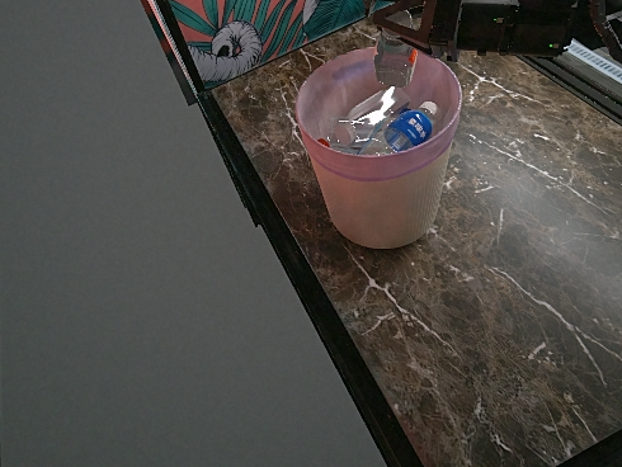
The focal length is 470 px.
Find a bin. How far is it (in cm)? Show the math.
Pixel: (356, 203)
Endpoints: (325, 202), (441, 194)
Size in the image = √((441 − 325)² + (202 − 194)²) = 116 px
Actual size ≈ 20.7 cm
Depth = focal length × actual size ÷ size in the image = 470 × 20.7 ÷ 116 = 83.9 cm
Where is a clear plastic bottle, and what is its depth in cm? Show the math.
Pixel: (399, 60)
Endpoints: (373, 54), (414, 64)
Size in the image = √((414 − 373)² + (64 − 54)²) = 42 px
Actual size ≈ 6.0 cm
Depth = focal length × actual size ÷ size in the image = 470 × 6.0 ÷ 42 = 67.1 cm
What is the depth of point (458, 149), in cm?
102.4
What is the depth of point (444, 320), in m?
0.80
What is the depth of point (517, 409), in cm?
70.1
